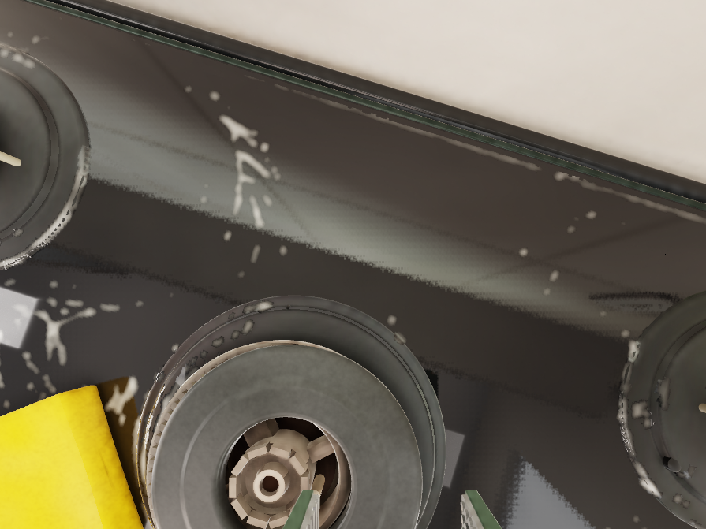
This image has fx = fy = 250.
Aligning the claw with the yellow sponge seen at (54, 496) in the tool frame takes 0.186 m left and 0.016 m down.
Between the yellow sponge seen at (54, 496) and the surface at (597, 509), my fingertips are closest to the surface at (597, 509).
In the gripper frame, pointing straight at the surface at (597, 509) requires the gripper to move down.
